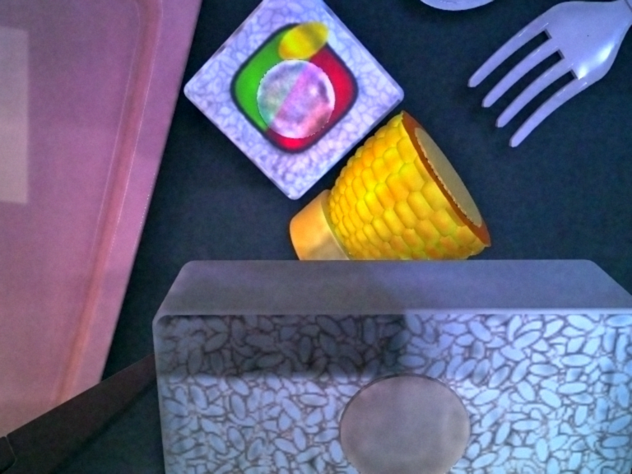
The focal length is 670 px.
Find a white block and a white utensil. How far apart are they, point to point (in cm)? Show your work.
White block: at (253, 85), depth ≈ 15.1 cm
White utensil: at (602, 34), depth ≈ 16.3 cm
Difference across the image ≈ 8.6 cm
Depth difference = 16.3 - 15.1 = 1.2 cm
Straight-line distance = √(difference across the image² + depth difference²) = √(8.6² + 1.2²) = 8.7 cm
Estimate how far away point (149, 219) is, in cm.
18.4
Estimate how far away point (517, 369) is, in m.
0.09
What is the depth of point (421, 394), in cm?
9.4
